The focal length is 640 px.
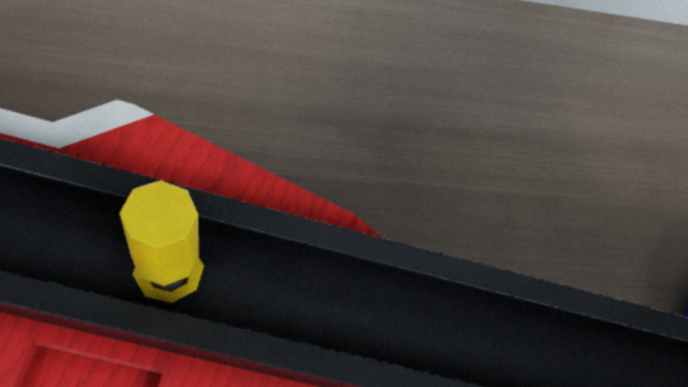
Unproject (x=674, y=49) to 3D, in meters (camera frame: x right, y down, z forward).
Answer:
(0.227, -0.098, 0.441)

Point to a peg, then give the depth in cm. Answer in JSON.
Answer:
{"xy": [156, 235], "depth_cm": 14.4}

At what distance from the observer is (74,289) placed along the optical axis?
0.163 metres

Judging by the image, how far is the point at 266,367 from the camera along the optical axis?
0.544 feet

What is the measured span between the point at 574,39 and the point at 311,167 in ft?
0.686

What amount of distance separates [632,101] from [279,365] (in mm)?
335

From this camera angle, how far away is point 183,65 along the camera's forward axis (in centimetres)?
35.5

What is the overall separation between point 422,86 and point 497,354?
224mm

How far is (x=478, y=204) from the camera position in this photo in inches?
13.82

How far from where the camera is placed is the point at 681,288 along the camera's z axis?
0.351 meters

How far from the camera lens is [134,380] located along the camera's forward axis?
0.559ft

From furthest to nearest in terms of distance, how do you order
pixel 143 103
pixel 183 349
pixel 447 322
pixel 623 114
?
1. pixel 623 114
2. pixel 143 103
3. pixel 447 322
4. pixel 183 349

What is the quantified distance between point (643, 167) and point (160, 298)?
1.040 feet

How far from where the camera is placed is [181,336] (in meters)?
0.162

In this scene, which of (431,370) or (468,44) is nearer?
(431,370)

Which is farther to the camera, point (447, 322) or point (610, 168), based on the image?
point (610, 168)

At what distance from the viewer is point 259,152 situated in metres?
0.339

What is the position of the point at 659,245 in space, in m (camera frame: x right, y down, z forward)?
(0.181, 0.030, 0.362)
